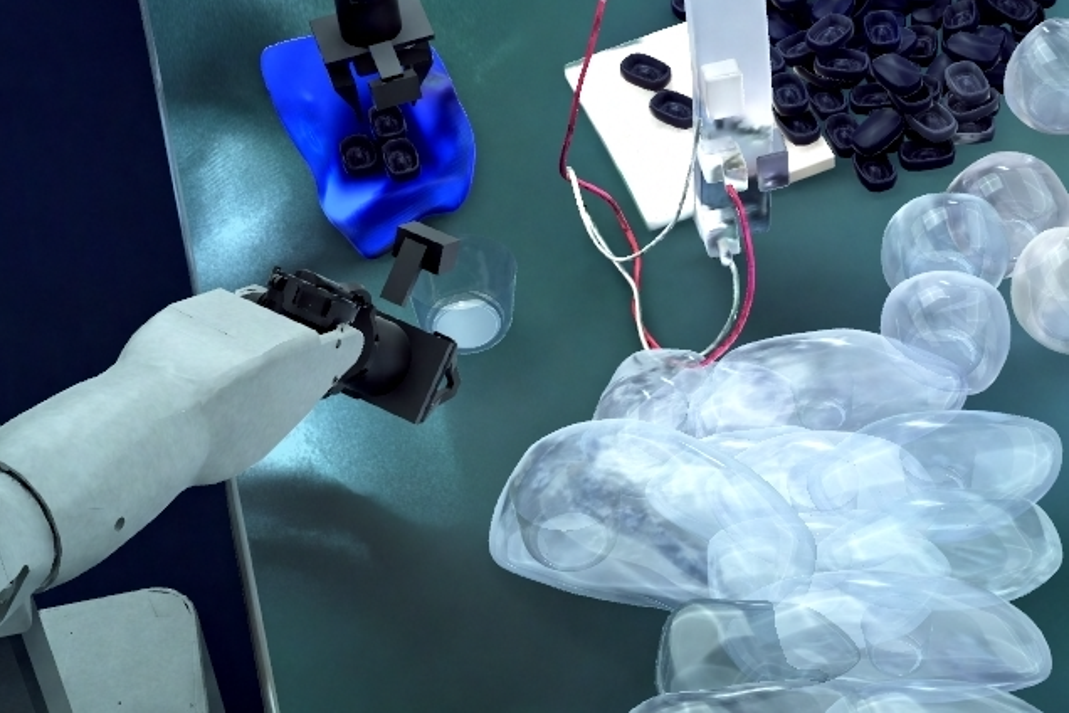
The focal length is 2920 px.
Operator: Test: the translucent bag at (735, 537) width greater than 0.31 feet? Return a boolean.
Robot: true
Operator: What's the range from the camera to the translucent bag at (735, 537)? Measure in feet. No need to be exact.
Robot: 7
